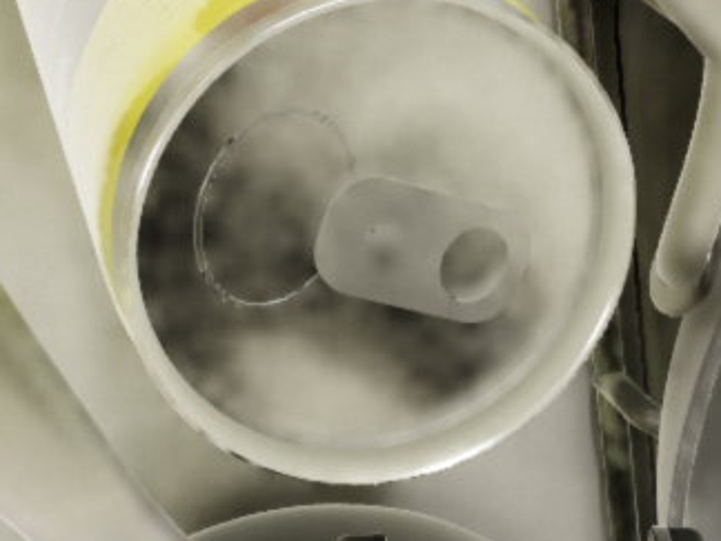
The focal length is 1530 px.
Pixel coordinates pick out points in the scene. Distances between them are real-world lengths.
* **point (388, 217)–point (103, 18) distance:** 4.5 cm.
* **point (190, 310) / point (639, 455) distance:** 22.5 cm.
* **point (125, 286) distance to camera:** 14.9 cm.
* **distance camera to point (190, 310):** 15.6 cm.
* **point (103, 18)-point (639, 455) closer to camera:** Point (103, 18).
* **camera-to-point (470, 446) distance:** 16.7 cm.
